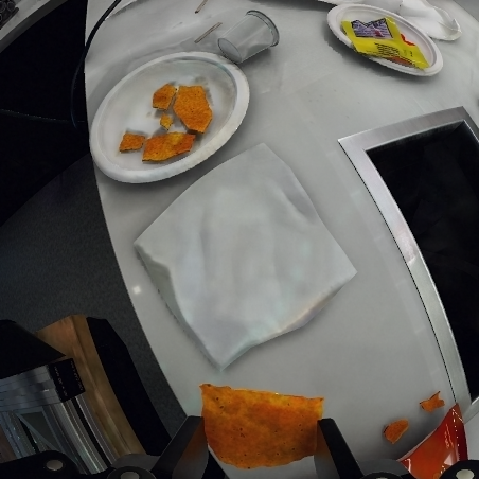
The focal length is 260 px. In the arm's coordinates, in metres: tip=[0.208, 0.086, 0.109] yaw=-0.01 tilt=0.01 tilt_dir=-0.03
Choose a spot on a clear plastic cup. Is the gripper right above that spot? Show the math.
Clear plastic cup: at (248, 33)
Where the gripper would land: (264, 371)
Error right in the image ≈ -0.016 m
Error up in the image ≈ 0.283 m
Image right, in the arm's axes = (cos(yaw), sin(yaw)) = (cos(-0.01), sin(-0.01)) = (1.000, -0.010)
Image up, in the arm's axes = (-sin(yaw), cos(yaw)) = (0.010, 1.000)
Move = error right * image right + error up * image up = -0.016 * (1.000, -0.010) + 0.283 * (0.010, 1.000) = (-0.013, 0.283) m
Goal = tip + move = (0.208, 0.086) + (-0.013, 0.283) = (0.195, 0.369) m
Distance to move = sqrt((-0.013)^2 + 0.283^2) = 0.283 m
Lined up (within 0.02 m)? 0.283 >= 0.02, so no
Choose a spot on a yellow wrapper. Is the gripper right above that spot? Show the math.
Yellow wrapper: at (387, 42)
Where the gripper would land: (264, 371)
Error right in the image ≈ 0.134 m
Error up in the image ≈ 0.317 m
Image right, in the arm's axes = (cos(yaw), sin(yaw)) = (cos(-0.01), sin(-0.01)) = (1.000, -0.010)
Image up, in the arm's axes = (-sin(yaw), cos(yaw)) = (0.010, 1.000)
Move = error right * image right + error up * image up = 0.134 * (1.000, -0.010) + 0.317 * (0.010, 1.000) = (0.137, 0.316) m
Goal = tip + move = (0.208, 0.086) + (0.137, 0.316) = (0.345, 0.402) m
Distance to move = sqrt(0.137^2 + 0.316^2) = 0.344 m
Lined up (within 0.02 m)? 0.344 >= 0.02, so no
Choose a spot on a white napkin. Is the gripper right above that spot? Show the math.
White napkin: at (236, 219)
Where the gripper would land: (264, 371)
Error right in the image ≈ -0.019 m
Error up in the image ≈ 0.108 m
Image right, in the arm's axes = (cos(yaw), sin(yaw)) = (cos(-0.01), sin(-0.01)) = (1.000, -0.010)
Image up, in the arm's axes = (-sin(yaw), cos(yaw)) = (0.010, 1.000)
Move = error right * image right + error up * image up = -0.019 * (1.000, -0.010) + 0.108 * (0.010, 1.000) = (-0.018, 0.108) m
Goal = tip + move = (0.208, 0.086) + (-0.018, 0.108) = (0.190, 0.194) m
Distance to move = sqrt((-0.018)^2 + 0.108^2) = 0.109 m
Lined up (within 0.02 m)? 0.109 >= 0.02, so no
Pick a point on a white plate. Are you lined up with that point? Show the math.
White plate: at (105, 138)
Where the gripper would land: (264, 371)
Error right in the image ≈ -0.145 m
Error up in the image ≈ 0.190 m
Image right, in the arm's axes = (cos(yaw), sin(yaw)) = (cos(-0.01), sin(-0.01)) = (1.000, -0.010)
Image up, in the arm's axes = (-sin(yaw), cos(yaw)) = (0.010, 1.000)
Move = error right * image right + error up * image up = -0.145 * (1.000, -0.010) + 0.190 * (0.010, 1.000) = (-0.143, 0.191) m
Goal = tip + move = (0.208, 0.086) + (-0.143, 0.191) = (0.065, 0.277) m
Distance to move = sqrt((-0.143)^2 + 0.191^2) = 0.239 m
Lined up (within 0.02 m)? 0.239 >= 0.02, so no
